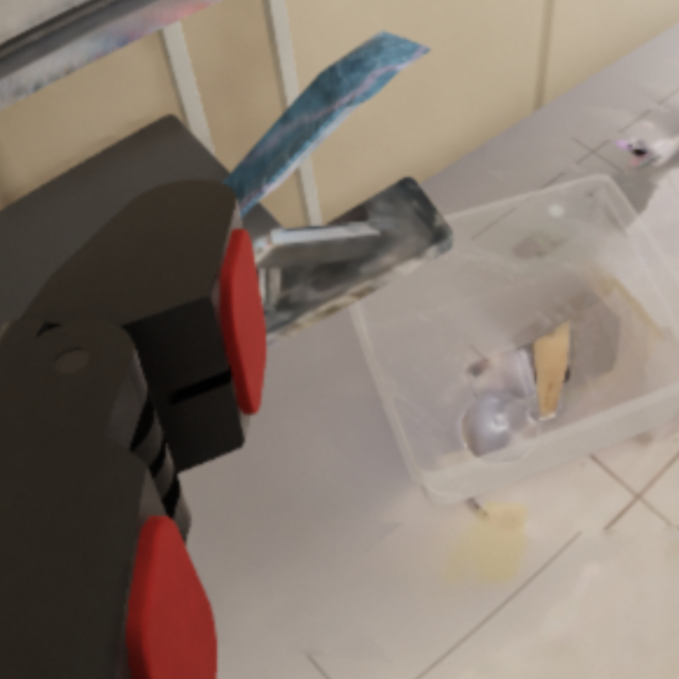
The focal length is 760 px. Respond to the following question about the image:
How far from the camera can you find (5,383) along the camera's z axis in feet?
0.37

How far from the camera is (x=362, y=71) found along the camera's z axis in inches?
25.99

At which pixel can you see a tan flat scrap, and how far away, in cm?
(556, 355), 124.6 cm

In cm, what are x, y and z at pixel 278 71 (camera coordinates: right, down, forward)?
(-9.6, -39.3, 107.5)

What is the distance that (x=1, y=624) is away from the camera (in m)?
0.08

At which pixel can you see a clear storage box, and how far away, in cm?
[444,330], 133.0 cm

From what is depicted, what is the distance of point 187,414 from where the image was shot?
5.62 inches

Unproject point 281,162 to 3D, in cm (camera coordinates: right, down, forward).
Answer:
(-6.2, -18.0, 76.3)

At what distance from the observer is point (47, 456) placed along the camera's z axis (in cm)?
10.0

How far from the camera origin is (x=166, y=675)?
8.7 centimetres

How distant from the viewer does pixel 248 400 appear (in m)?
0.15

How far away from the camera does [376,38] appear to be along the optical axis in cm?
67.9
